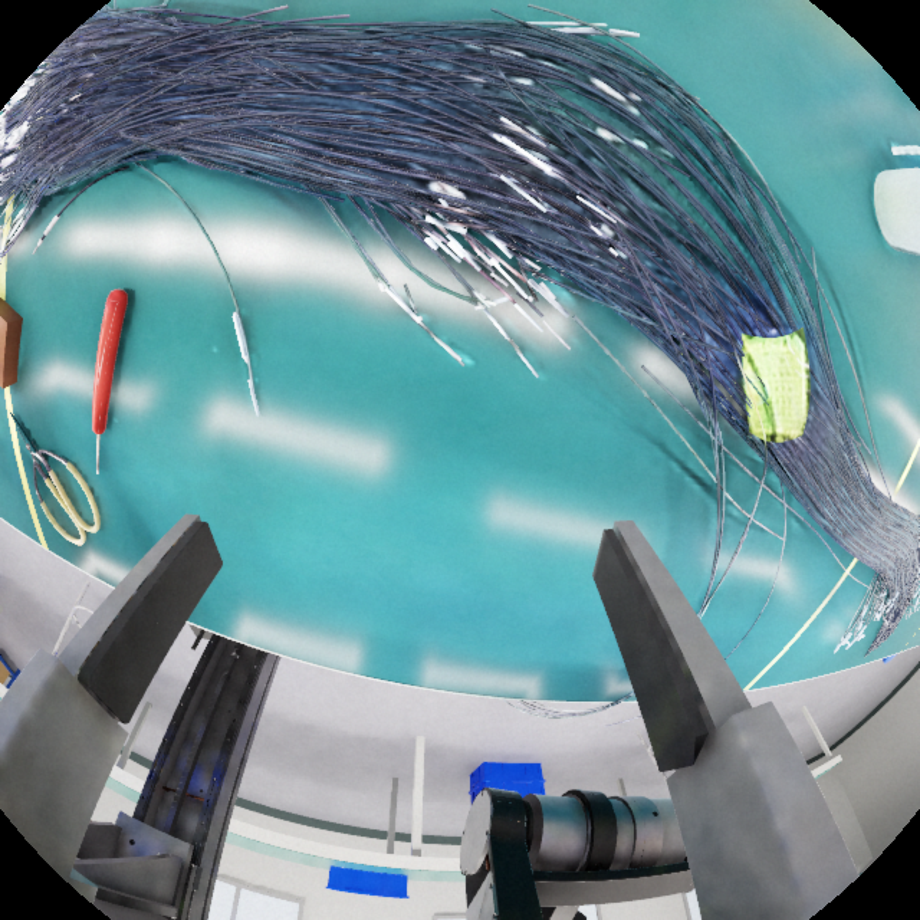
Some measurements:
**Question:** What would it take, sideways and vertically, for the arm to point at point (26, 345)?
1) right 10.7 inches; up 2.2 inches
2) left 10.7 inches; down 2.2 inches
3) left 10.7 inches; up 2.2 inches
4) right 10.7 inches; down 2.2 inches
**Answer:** 3)

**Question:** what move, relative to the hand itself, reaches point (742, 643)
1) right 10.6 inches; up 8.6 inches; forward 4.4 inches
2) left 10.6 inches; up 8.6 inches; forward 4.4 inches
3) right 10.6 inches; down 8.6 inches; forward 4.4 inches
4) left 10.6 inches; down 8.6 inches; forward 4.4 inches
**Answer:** 3)

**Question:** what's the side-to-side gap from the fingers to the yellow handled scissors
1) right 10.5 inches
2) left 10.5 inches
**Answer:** 2)

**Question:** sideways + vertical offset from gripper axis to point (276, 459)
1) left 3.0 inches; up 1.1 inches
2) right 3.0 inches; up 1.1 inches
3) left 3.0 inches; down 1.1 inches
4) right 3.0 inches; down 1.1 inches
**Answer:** 3)

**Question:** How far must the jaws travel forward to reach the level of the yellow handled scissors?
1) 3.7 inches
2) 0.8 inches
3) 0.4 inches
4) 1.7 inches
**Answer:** 1)

